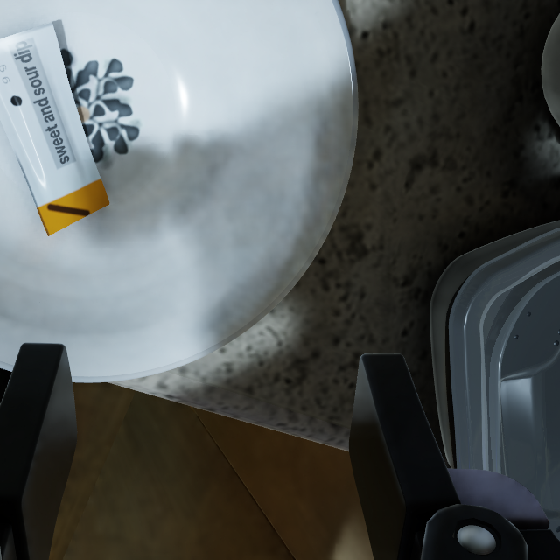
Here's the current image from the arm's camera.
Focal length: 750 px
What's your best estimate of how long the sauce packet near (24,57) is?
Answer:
0.063 m
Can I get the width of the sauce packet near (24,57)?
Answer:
0.025 m
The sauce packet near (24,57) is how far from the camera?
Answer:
0.241 m
